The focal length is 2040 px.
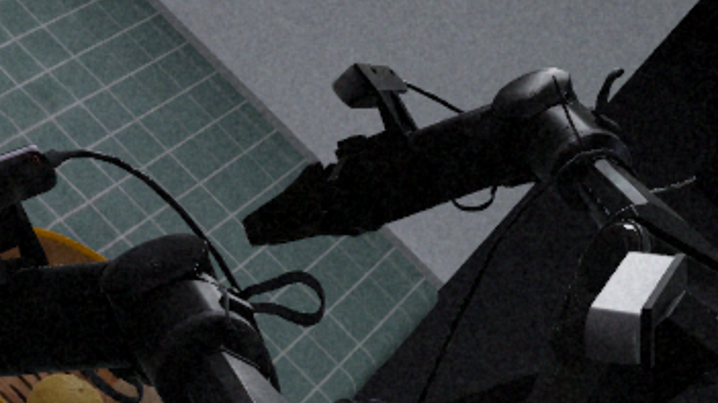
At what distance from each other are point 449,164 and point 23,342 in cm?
44.6

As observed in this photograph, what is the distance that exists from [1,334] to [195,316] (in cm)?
15.9

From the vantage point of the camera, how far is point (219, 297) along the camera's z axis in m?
1.002

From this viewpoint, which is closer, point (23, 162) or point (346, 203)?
point (23, 162)

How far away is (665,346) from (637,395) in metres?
0.307

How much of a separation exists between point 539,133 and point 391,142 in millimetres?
125

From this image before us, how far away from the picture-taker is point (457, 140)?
4.717 feet

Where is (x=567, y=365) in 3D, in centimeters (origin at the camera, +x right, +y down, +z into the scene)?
(12.5, 9.8, 122.9)

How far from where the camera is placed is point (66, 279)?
1070 mm

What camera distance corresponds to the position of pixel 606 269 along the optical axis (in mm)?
1204

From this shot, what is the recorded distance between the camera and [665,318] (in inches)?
35.79

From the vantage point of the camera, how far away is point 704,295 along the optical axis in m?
1.206

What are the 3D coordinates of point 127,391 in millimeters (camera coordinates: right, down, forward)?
(-159, 131, 1401)

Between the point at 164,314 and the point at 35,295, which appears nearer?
the point at 164,314

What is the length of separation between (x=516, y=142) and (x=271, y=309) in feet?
1.496

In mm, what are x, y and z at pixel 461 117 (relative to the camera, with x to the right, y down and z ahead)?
(73, -60, 1449)

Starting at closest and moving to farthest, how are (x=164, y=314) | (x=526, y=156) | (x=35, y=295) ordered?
(x=164, y=314), (x=35, y=295), (x=526, y=156)

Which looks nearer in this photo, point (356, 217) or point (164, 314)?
point (164, 314)

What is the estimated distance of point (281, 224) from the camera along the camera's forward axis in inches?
58.41

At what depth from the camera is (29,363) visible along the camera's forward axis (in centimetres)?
108.6

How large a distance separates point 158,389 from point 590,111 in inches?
21.17

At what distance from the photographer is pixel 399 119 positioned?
4.892 ft

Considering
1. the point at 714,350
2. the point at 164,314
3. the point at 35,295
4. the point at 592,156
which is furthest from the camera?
the point at 592,156
